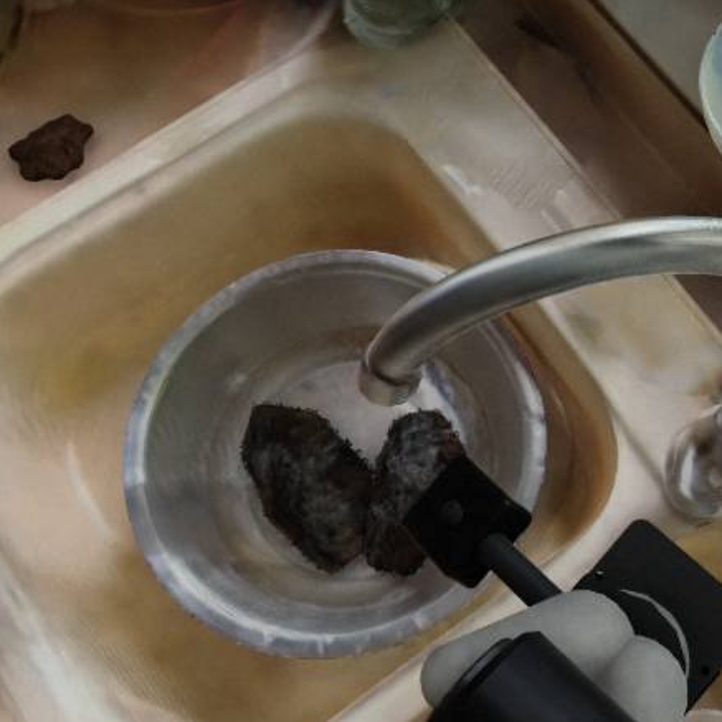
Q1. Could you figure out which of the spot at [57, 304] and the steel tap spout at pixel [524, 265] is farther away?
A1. spot at [57, 304]

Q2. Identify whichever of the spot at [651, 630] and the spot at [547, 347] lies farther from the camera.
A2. spot at [547, 347]

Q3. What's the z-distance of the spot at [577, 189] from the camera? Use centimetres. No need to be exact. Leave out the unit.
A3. 62

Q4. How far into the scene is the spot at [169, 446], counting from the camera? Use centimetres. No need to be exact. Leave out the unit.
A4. 69

